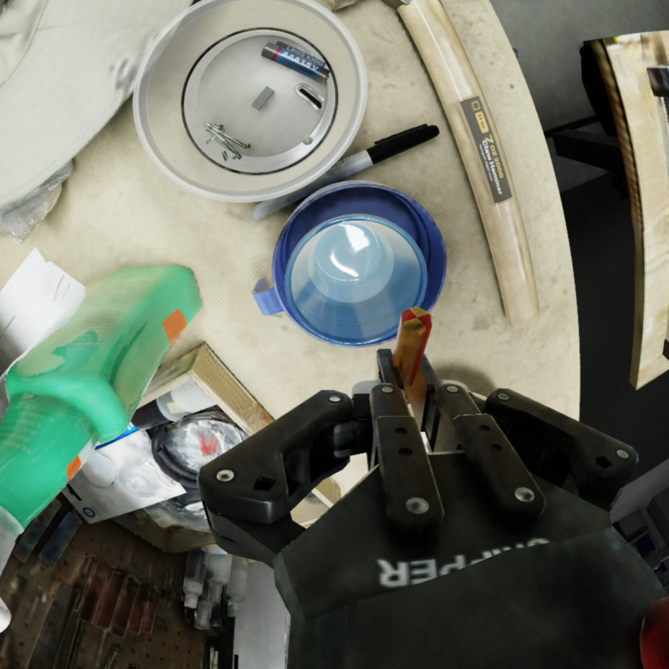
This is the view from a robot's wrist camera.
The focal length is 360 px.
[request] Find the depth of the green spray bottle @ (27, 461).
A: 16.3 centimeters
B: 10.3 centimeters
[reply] B: 10.3 centimeters
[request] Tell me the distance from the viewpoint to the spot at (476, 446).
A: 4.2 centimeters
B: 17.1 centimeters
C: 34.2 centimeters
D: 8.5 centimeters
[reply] D: 8.5 centimeters
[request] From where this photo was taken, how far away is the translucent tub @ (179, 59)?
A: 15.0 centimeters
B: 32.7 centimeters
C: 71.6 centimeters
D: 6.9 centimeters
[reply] A: 15.0 centimeters
